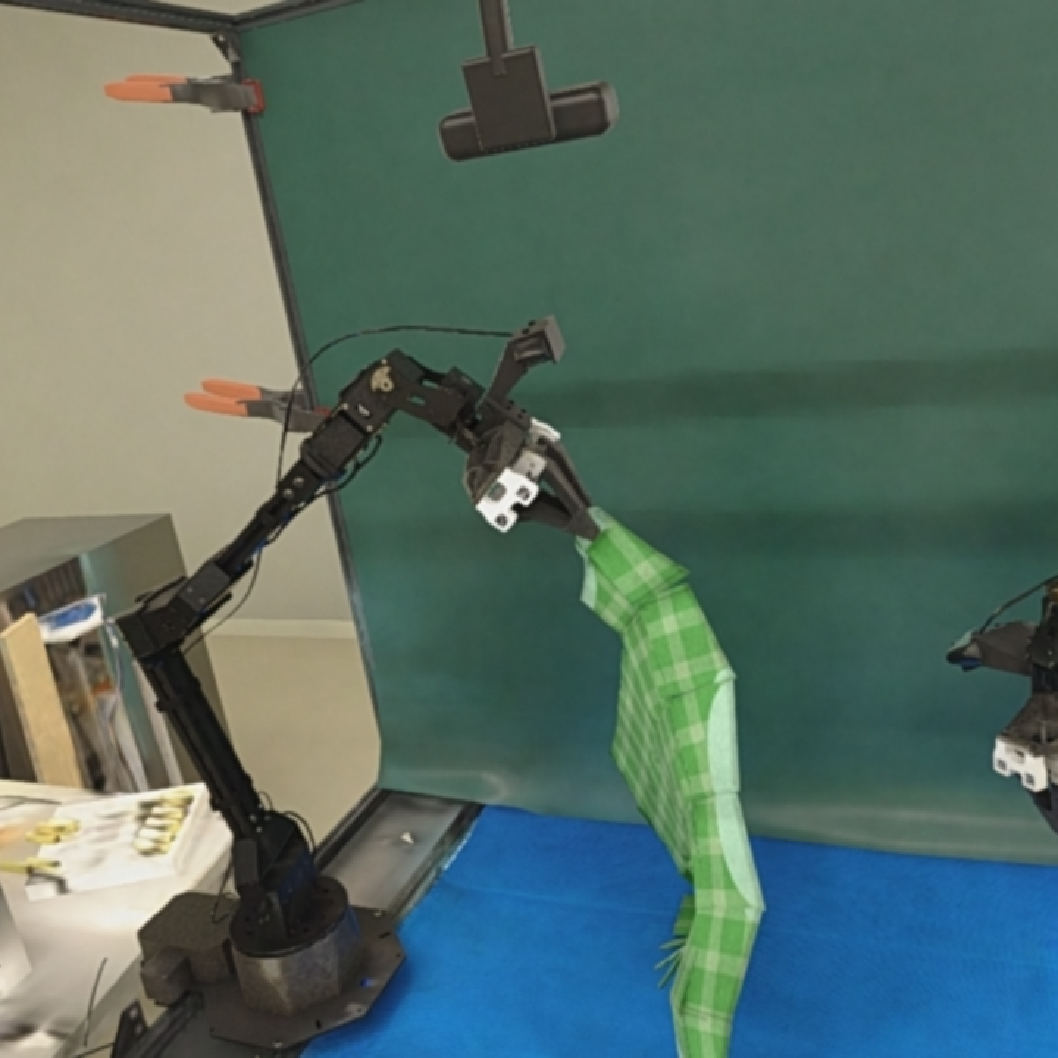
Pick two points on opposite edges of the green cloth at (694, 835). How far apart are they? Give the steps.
Actual size: about 38.7 cm
Opposite edges: (638, 537), (731, 1030)
Size in pixels = sqrt((731 - 638)^2 + (1030 - 537)^2) = 502 px
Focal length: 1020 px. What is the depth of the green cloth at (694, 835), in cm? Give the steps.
Depth = focal length * actual size / size in pixels = 1020 * 38.7 / 502 = 78.6 cm
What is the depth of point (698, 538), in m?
1.18
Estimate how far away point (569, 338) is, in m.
1.16
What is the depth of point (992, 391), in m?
1.02
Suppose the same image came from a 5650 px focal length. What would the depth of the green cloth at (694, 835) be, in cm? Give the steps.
Depth = focal length * actual size / size in pixels = 5650 * 38.7 / 502 = 435.6 cm
